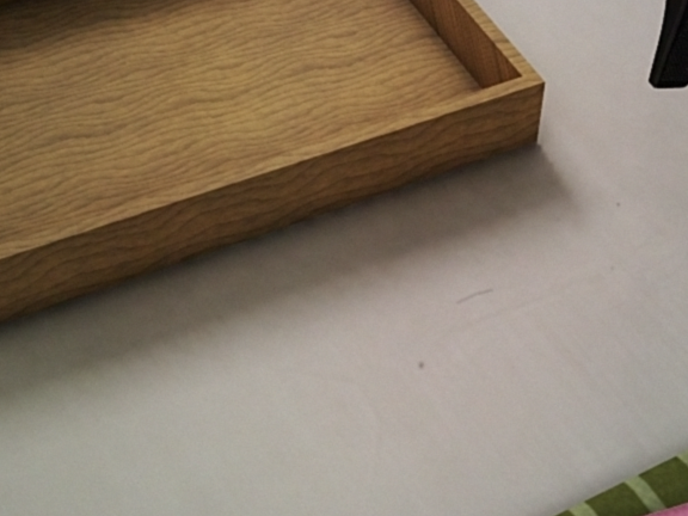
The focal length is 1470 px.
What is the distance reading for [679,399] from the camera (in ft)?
2.028

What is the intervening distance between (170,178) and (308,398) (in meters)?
0.143

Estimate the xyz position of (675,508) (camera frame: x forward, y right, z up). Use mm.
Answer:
(566, 128, -97)

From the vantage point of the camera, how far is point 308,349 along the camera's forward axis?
25.02 inches

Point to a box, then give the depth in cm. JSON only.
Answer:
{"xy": [184, 44], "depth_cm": 76.5}

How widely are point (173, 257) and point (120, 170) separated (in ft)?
0.211

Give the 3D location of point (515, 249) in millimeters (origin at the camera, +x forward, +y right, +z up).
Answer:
(676, 79, 4)

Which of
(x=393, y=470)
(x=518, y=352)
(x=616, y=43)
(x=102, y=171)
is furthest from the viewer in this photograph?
(x=616, y=43)

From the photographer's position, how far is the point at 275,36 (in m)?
0.771

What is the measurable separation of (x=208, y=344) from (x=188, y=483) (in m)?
0.071

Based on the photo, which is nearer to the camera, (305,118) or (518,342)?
(518,342)

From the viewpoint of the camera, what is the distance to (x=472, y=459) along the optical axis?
59.7 centimetres

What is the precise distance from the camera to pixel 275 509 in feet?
1.907

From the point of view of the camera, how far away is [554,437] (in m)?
0.605

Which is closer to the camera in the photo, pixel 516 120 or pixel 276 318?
pixel 276 318

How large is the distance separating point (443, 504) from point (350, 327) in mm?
98

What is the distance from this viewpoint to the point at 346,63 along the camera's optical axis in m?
0.756

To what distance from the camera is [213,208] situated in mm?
652
